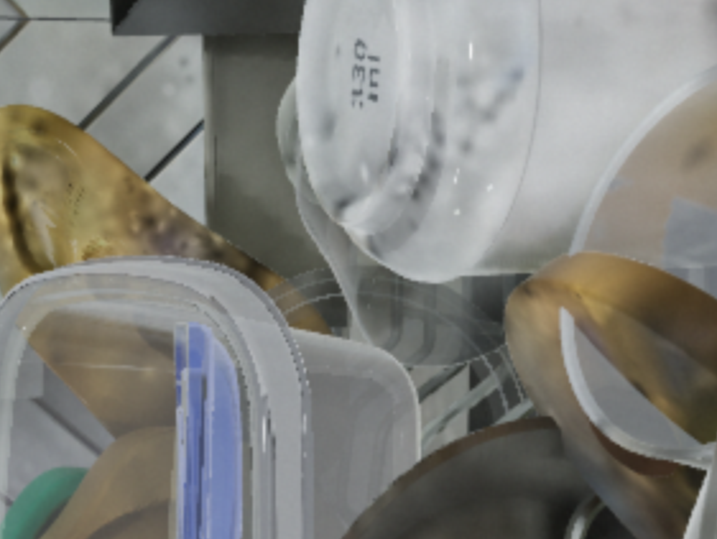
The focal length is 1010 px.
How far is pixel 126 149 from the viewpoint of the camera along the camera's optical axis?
548 millimetres

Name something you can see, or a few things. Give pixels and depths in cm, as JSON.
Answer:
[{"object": "blue lid", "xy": [215, 435], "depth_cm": 14.4}]

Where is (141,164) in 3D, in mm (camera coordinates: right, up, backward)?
(-120, 58, -553)

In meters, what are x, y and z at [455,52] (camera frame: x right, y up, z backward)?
(0.016, 0.036, -0.180)

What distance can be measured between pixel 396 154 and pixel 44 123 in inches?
6.55

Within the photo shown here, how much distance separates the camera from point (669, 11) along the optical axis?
0.616 feet

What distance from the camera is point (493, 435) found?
218 mm

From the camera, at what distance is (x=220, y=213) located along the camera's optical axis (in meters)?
0.411

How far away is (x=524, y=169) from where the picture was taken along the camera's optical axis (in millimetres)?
183

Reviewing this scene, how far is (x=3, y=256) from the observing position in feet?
1.076

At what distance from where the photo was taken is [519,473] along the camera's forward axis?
237 mm

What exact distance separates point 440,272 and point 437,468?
4.1 centimetres

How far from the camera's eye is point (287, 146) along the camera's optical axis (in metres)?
0.340
